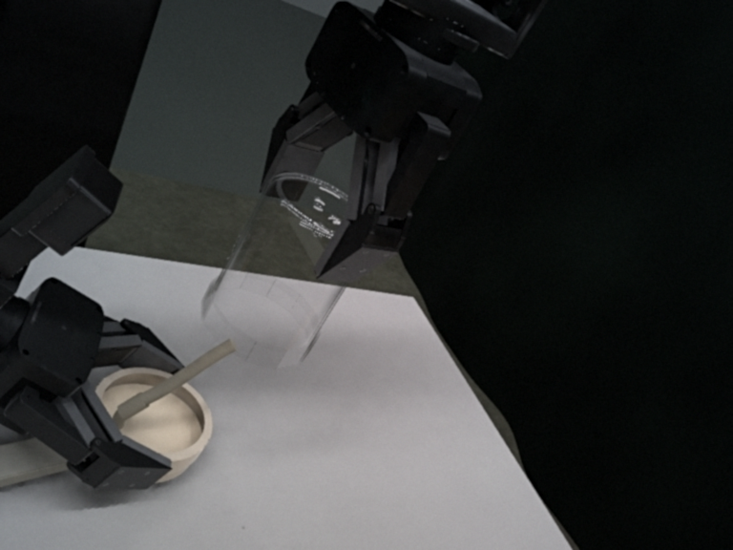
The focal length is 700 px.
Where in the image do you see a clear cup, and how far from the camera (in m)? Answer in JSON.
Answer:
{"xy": [286, 307], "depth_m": 0.398}

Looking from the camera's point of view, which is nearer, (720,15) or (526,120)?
(720,15)

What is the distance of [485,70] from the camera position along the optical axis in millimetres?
2228

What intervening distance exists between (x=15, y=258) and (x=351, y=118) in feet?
0.65

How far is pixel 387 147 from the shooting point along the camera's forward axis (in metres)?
0.35

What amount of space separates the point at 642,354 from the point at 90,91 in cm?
128.1

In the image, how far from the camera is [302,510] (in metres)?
0.52

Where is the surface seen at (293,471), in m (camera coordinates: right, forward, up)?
(-0.057, 0.543, -0.153)

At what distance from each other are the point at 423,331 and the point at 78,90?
46.3cm

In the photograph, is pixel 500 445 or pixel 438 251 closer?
pixel 500 445

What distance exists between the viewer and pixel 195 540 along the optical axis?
45.7 centimetres

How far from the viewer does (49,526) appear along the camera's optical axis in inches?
16.55

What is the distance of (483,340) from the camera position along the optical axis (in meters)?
2.02

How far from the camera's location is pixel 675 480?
1491 millimetres

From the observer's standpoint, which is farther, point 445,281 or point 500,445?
point 445,281

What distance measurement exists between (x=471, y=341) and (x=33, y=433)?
68.16 inches

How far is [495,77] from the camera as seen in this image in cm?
218.6

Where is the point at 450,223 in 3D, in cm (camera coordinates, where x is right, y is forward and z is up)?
(26.9, 224.2, 16.4)
